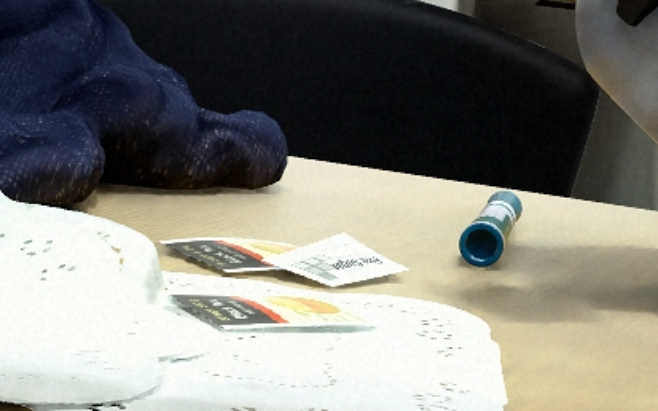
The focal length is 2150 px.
### what is distance of the point at 352,206 to the camera
(Unit: centimetres)
About 109.6 centimeters.

### hey which is further back, the point at 220,402 or the marker seen at 485,238
The marker seen at 485,238.

### How far does the camera sit from the tea bag packet seen at 209,254? (Unit: centimetres)
About 90.0 centimeters.

### does the small white paper packet seen at 316,265 sit closer to the lens than the point at 649,391 does
(yes/no)
No.

### What depth would a depth sensor at the camera report for the point at 383,364? (Unit: centimetres)
About 73.6 centimeters.

